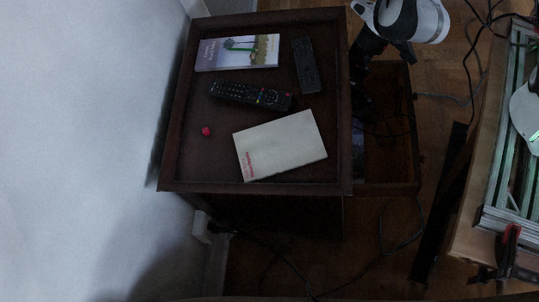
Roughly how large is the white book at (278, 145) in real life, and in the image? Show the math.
Actual span ≈ 18.5 cm
Opposite edges: (239, 158), (318, 133)
Span in the image = √((318 − 239)² + (158 − 133)²) = 83 px
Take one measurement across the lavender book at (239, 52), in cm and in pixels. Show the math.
Actual span ≈ 21.8 cm
Opposite edges: (197, 55), (279, 50)
Span in the image = √((279 − 197)² + (55 − 50)²) = 82 px
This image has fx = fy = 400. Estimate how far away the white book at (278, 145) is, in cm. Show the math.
Depth = focal length × actual span ÷ span in the image = 400 × 18.5 ÷ 83 = 89.2 cm
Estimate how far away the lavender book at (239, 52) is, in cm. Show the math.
Depth = focal length × actual span ÷ span in the image = 400 × 21.8 ÷ 82 = 106.3 cm
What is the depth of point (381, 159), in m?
1.01
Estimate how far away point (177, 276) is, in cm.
105.6
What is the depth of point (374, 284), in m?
1.28
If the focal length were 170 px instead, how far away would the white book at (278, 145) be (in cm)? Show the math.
Depth = focal length × actual span ÷ span in the image = 170 × 18.5 ÷ 83 = 37.9 cm
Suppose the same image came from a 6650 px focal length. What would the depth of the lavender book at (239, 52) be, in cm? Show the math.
Depth = focal length × actual span ÷ span in the image = 6650 × 21.8 ÷ 82 = 1767.9 cm
